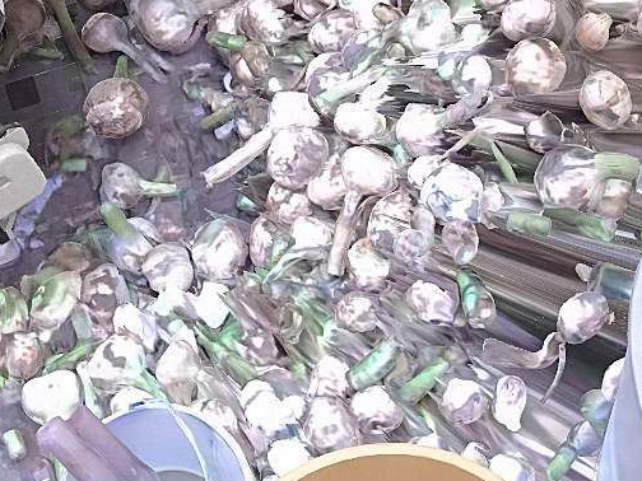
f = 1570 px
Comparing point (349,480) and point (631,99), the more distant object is point (631,99).
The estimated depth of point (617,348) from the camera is 1.5m.
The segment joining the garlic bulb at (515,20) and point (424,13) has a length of 0.1m.
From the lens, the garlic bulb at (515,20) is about 1.4m away.
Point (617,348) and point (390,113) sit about 0.3m from each other.
